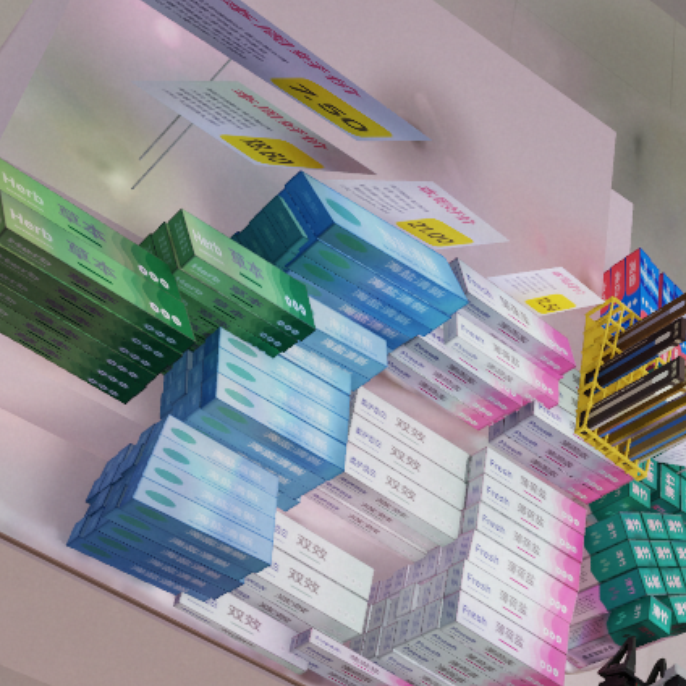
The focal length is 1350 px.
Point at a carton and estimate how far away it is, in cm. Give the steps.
Position in the image: (486, 639)
Endpoints: (443, 605), (564, 679)
Size in the image = √((564 − 443)² + (679 − 605)²) = 142 px
Real size ≈ 23.5 cm
Distance = focal length × real size ÷ size in the image = 1350 × 23.5 ÷ 142 = 223.4 cm
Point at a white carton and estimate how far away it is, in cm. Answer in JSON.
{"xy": [335, 570], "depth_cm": 222.2}
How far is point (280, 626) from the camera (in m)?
2.20
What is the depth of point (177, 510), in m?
1.95
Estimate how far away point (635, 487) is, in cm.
232.5
